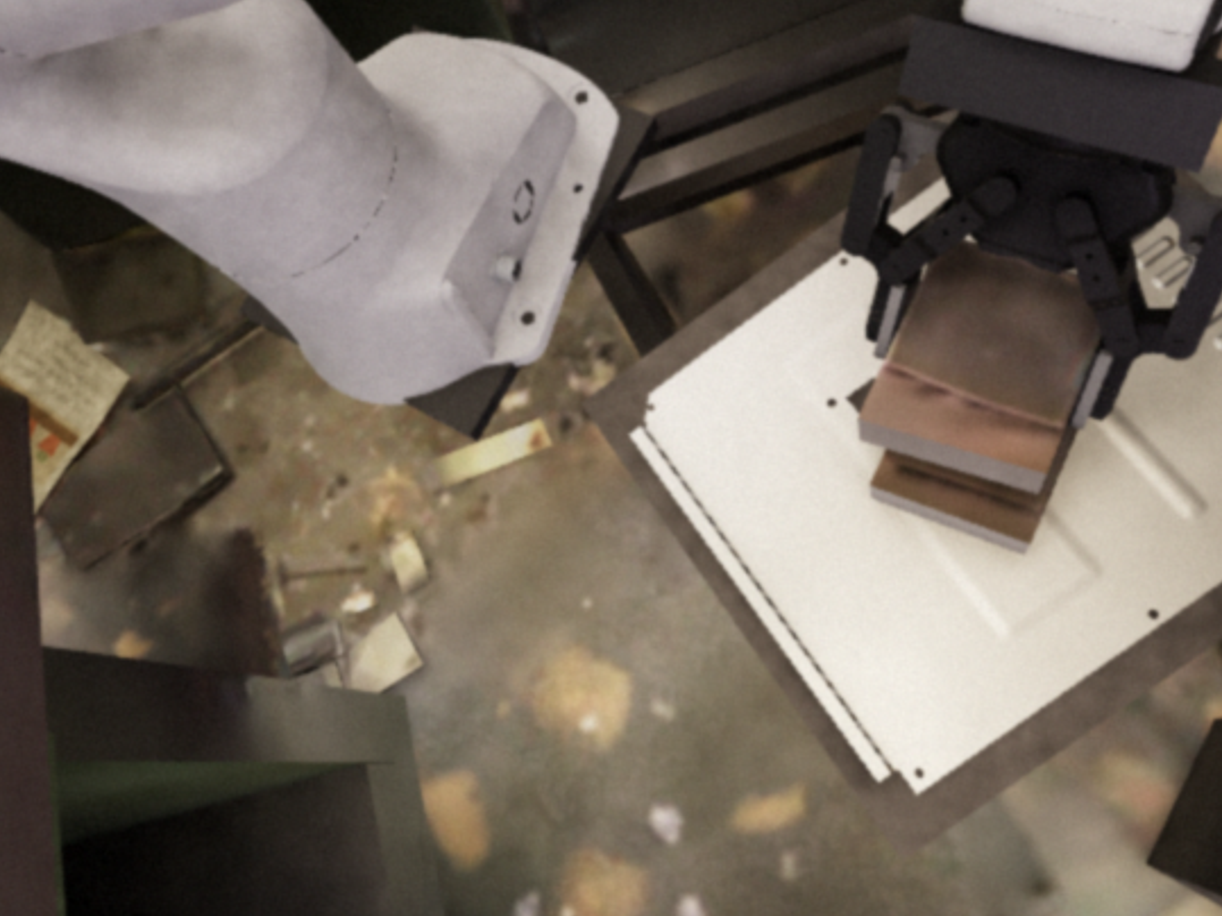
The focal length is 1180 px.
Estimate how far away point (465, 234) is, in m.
0.569
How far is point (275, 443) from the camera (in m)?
1.381
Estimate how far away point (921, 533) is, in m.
0.580
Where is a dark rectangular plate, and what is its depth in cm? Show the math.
Pixel: (153, 461)
Edges: (52, 528), (204, 430)
Size in pixels = sqrt((204 - 52)**2 + (528 - 430)**2) = 181 px
Real size ~ 22.4 cm
Distance from the camera = focal length * real size / size in pixels = 1180 * 22.4 / 181 = 146.0 cm
